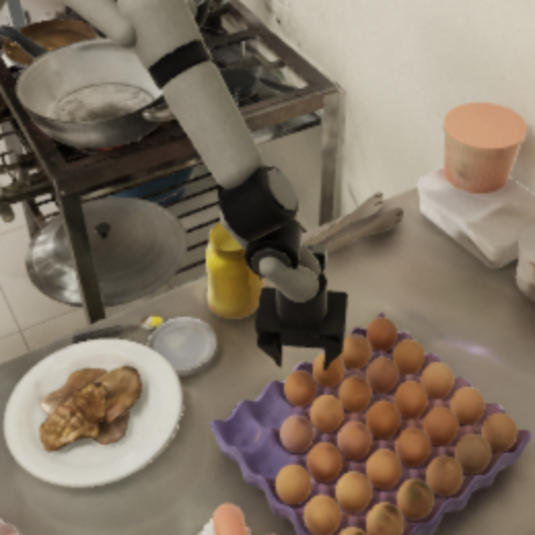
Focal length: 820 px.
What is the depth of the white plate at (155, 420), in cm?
108.3
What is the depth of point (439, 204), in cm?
129.4
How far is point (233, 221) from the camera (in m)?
0.82
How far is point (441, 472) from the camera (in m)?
0.93
